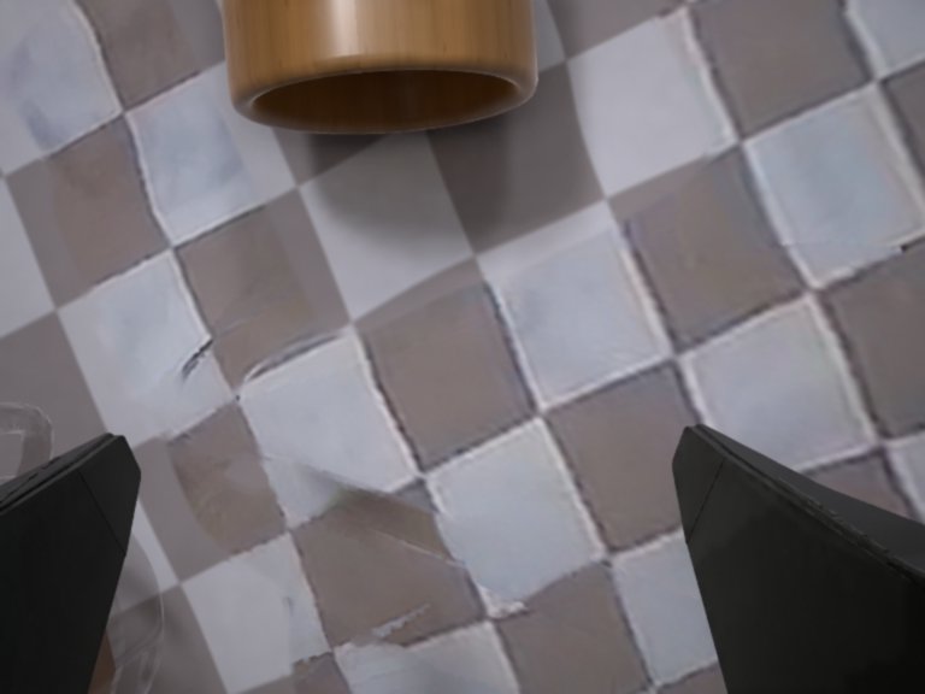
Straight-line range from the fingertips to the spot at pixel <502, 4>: 10 cm.
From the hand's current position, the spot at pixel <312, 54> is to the left.
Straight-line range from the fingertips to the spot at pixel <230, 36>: 11 cm.
